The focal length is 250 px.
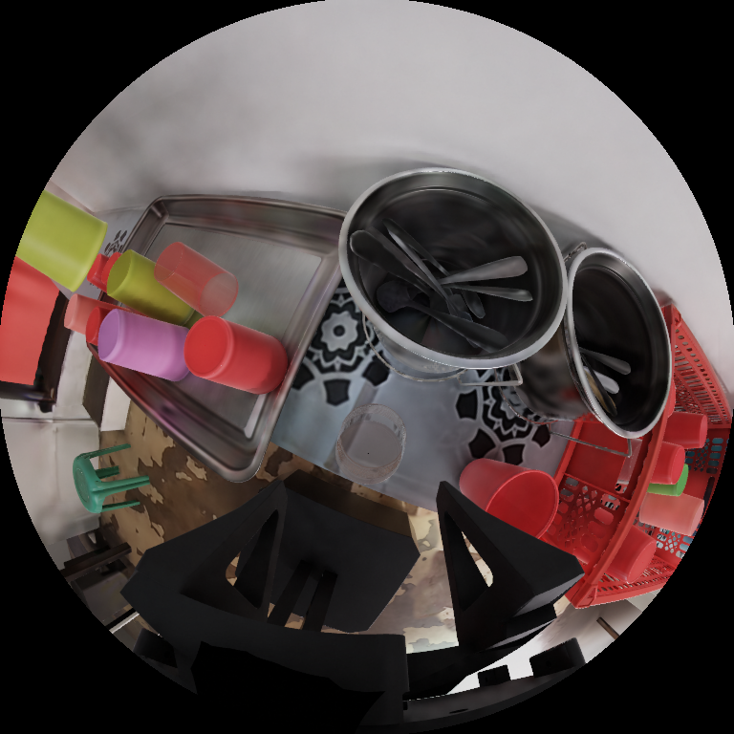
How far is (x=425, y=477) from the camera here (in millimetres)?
261

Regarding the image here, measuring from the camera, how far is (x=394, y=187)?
0.16m

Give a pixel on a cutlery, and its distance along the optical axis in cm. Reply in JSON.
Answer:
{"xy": [500, 268], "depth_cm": 18.6}

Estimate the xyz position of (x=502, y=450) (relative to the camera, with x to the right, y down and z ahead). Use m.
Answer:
(0.158, 0.098, 0.258)

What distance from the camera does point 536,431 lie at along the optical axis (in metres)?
0.26

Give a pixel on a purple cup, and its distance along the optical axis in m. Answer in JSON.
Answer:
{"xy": [125, 347], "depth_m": 0.183}

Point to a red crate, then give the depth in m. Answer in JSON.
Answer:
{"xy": [598, 475], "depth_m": 0.178}

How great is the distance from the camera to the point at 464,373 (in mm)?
273

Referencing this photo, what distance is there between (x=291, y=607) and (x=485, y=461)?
27.95 inches

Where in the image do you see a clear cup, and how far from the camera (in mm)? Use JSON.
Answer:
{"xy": [365, 445], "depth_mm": 181}

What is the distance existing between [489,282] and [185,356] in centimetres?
30.7

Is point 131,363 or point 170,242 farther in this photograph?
point 170,242

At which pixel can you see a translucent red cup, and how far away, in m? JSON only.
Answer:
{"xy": [192, 287], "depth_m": 0.229}

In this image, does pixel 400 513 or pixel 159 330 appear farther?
pixel 400 513

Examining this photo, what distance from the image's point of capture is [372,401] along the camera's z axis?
0.904 ft

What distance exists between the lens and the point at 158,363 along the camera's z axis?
0.779 ft

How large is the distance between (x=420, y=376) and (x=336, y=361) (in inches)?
3.74

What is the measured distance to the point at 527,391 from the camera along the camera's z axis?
0.22m

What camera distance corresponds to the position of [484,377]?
10.67 inches

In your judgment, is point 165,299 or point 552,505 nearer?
point 552,505

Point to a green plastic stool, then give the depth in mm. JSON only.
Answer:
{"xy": [109, 489], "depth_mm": 741}

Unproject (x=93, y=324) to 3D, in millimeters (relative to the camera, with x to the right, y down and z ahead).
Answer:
(-382, -59, 202)

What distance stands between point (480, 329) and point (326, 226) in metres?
0.23
